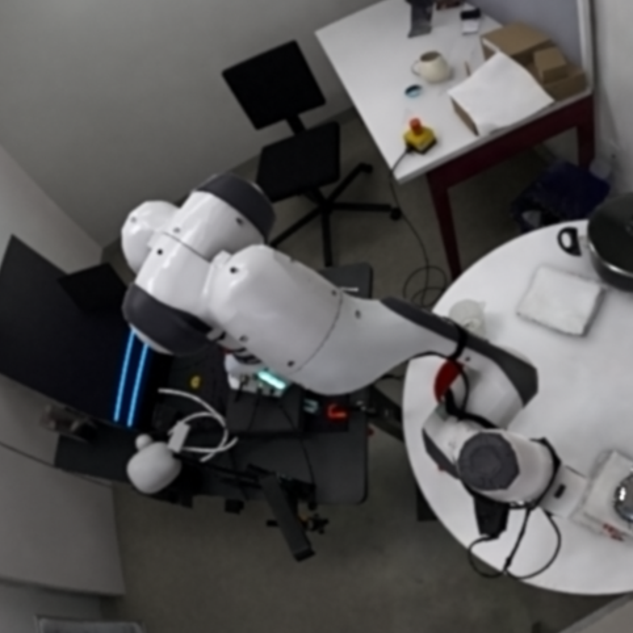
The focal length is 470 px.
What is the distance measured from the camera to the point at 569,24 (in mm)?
1132

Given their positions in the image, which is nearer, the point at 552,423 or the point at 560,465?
the point at 560,465

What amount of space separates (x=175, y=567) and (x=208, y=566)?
0.210m

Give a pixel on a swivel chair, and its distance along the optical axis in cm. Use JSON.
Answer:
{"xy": [309, 155], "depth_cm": 211.7}

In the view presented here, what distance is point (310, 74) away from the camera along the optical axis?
6.541ft

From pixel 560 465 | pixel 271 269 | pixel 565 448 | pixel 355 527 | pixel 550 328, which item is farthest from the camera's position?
pixel 355 527

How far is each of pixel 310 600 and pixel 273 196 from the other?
173.5 centimetres

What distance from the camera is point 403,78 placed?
170.0 centimetres

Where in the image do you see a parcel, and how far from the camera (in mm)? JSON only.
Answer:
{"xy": [508, 89], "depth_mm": 1260}

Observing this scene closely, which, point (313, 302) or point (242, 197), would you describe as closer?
point (313, 302)

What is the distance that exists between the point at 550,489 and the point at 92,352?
1.408 m

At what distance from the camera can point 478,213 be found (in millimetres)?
2114

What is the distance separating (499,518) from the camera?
0.595 m

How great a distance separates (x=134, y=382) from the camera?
1.291 metres

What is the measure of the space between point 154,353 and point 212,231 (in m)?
0.929

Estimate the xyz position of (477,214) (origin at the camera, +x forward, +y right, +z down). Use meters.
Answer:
(2.114, 0.774, -0.492)

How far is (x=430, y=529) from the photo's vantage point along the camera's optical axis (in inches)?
61.80

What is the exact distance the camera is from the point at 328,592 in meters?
1.628

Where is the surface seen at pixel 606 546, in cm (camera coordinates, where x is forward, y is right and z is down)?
(70.4, 51.4, 47.7)
